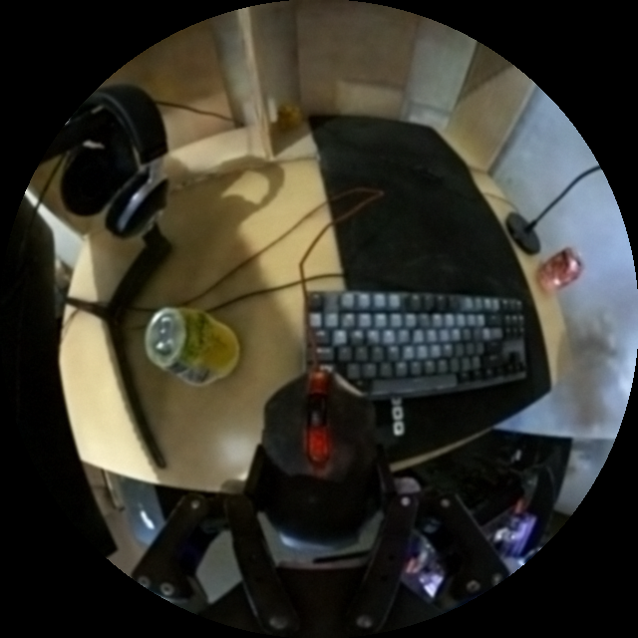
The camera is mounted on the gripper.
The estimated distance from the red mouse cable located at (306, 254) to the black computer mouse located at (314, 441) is 5.5 inches.
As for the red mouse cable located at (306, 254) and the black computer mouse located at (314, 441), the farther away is the red mouse cable.
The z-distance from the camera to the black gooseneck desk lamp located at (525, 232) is 13.0 inches.
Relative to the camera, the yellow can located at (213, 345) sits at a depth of 8.1 inches.
